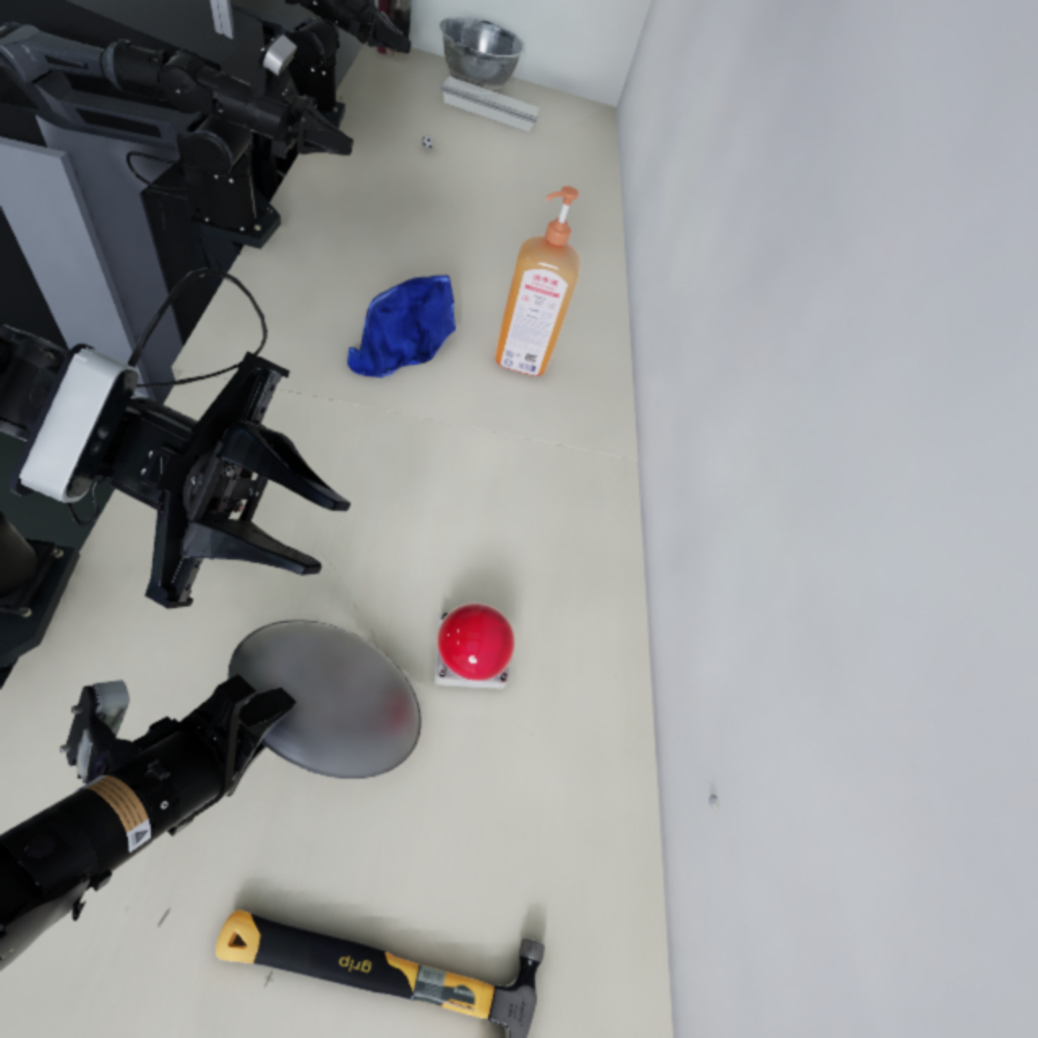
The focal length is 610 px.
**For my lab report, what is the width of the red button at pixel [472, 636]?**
87 millimeters

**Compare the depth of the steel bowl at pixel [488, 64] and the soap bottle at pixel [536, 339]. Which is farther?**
the steel bowl

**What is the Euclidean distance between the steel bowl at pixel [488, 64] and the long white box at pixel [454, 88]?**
100 millimeters

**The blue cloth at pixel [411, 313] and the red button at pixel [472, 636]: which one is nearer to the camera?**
the red button

